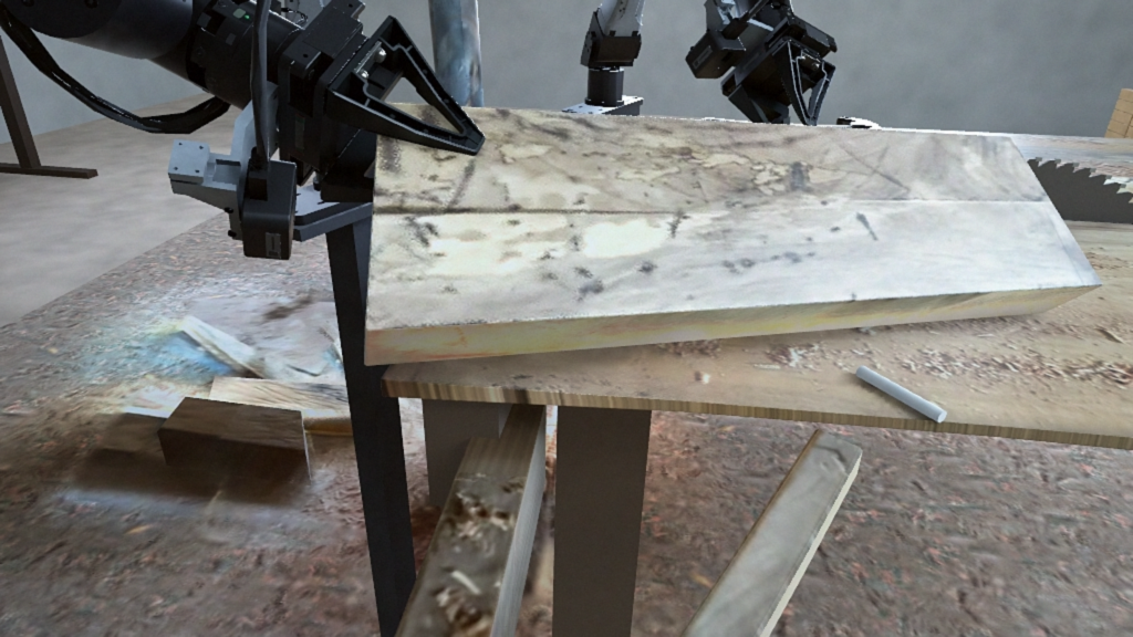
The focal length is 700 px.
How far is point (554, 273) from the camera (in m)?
0.373
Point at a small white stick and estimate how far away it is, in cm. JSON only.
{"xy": [922, 407], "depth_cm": 42.3}
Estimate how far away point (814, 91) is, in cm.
68.1
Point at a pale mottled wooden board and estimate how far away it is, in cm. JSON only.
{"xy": [721, 206], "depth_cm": 43.1}
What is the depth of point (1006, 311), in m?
0.530
